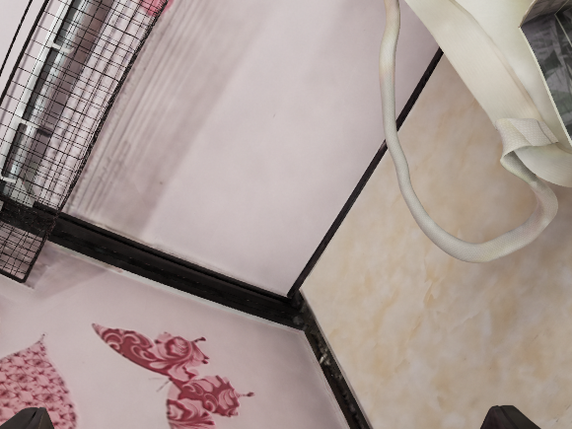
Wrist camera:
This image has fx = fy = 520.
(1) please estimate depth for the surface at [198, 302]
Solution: 67.8 cm
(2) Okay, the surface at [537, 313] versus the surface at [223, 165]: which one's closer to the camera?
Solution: The surface at [537, 313]
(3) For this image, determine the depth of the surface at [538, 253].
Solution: 39.3 cm
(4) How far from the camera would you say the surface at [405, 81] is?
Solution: 66.4 cm
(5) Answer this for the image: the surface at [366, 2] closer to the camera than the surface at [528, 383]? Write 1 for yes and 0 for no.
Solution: 0
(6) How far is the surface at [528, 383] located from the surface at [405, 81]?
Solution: 43.5 cm
